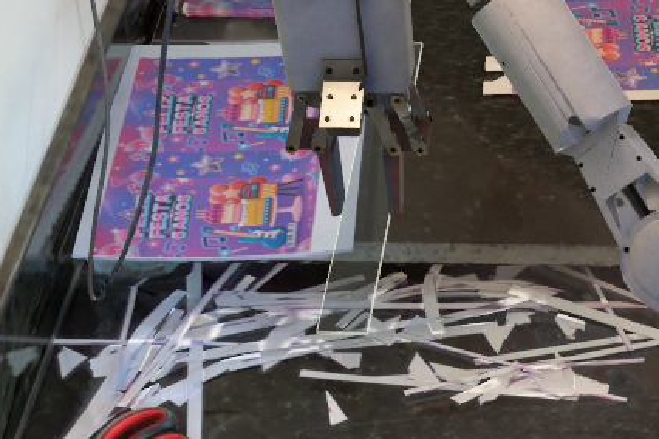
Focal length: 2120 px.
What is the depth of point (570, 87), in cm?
123.8
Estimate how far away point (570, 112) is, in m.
1.24
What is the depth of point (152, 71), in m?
1.82
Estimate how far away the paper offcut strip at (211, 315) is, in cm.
164.4
